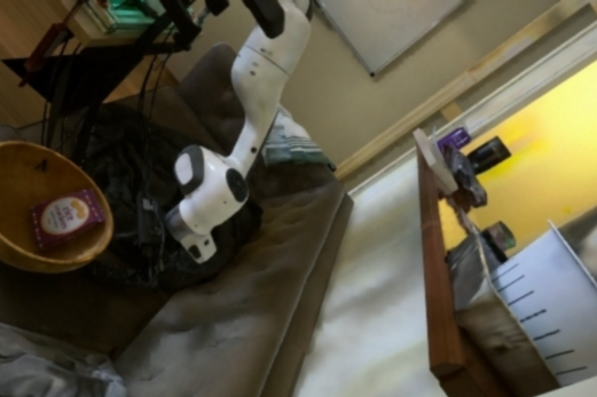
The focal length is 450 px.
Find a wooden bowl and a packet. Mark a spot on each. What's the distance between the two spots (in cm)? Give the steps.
Wooden bowl: at (2, 222), depth ~ 89.7 cm
Packet: at (62, 211), depth ~ 93.5 cm
Offset in the image plane ~ 10.6 cm
Depth offset = 93.5 - 89.7 = 3.8 cm
Distance = sqrt(offset in the image plane**2 + depth offset**2) = sqrt(10.6**2 + 3.8**2) = 11.3 cm
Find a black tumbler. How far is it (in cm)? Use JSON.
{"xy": [495, 155], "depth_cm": 149.4}
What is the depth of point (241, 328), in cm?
89.0
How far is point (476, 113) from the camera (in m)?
1.724
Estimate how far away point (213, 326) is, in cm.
94.9
